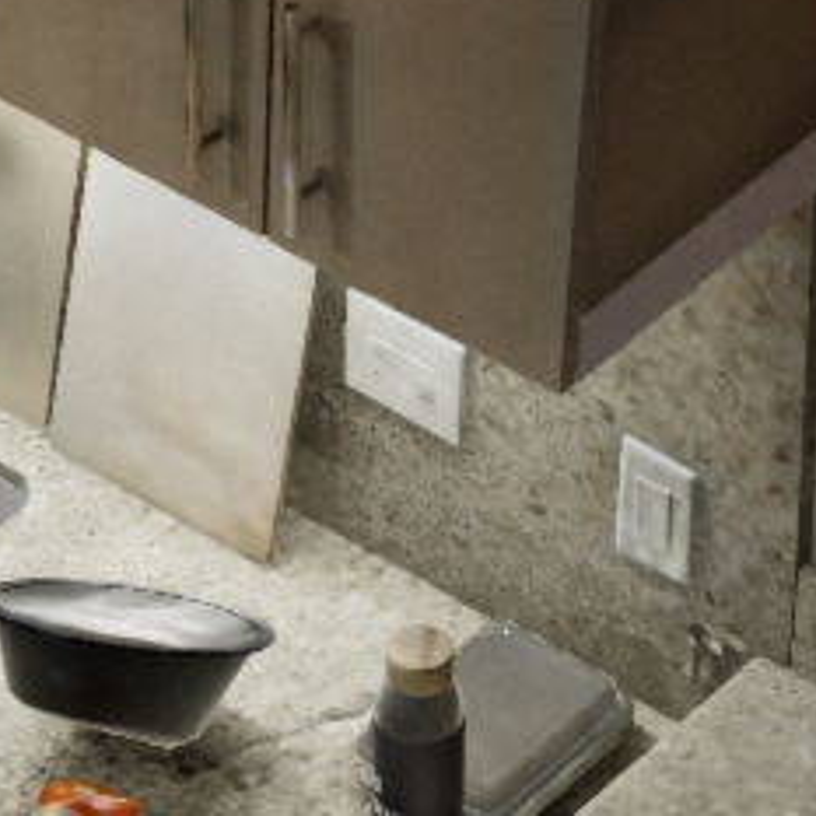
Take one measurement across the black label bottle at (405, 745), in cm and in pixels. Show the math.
True span ≈ 7.1 cm
Endpoints: (371, 745), (465, 745)
Span in the image = 465 - 371 = 94 px
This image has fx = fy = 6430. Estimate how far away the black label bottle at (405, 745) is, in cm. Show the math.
Depth = focal length · true span / span in the image = 6430 · 7.1 / 94 = 485.7 cm
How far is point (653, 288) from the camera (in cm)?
452.7
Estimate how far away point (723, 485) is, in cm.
490.0
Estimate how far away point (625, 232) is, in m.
4.46
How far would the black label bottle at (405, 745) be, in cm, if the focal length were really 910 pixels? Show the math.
Depth = focal length · true span / span in the image = 910 · 7.1 / 94 = 68.7 cm
